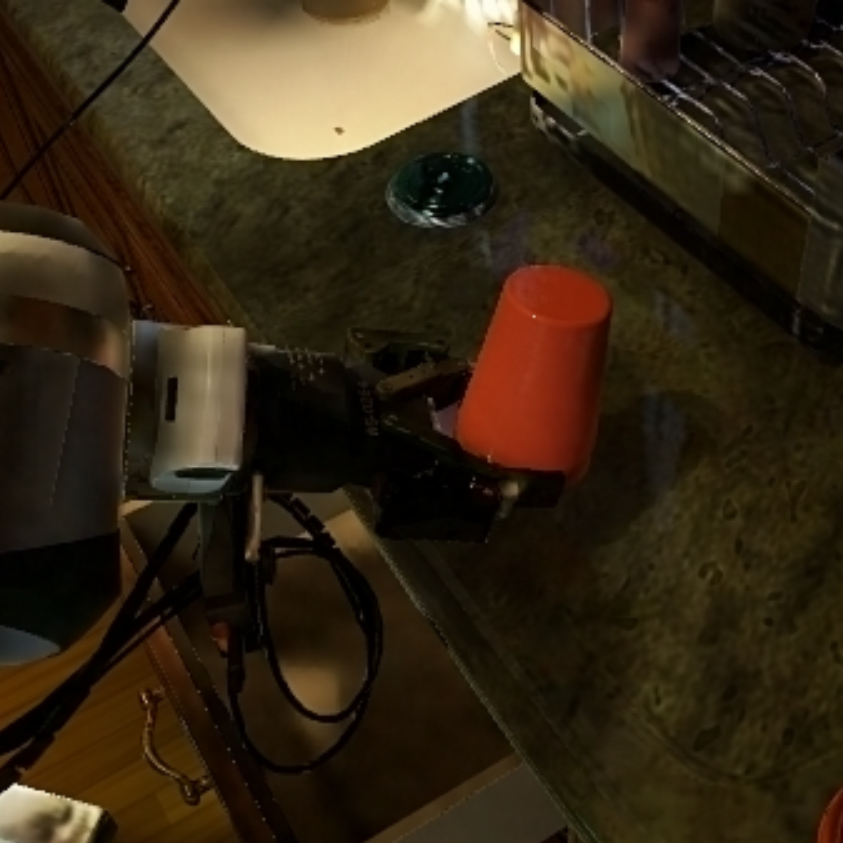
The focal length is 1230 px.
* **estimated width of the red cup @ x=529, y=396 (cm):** 6.4
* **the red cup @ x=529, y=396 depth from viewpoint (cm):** 61.5
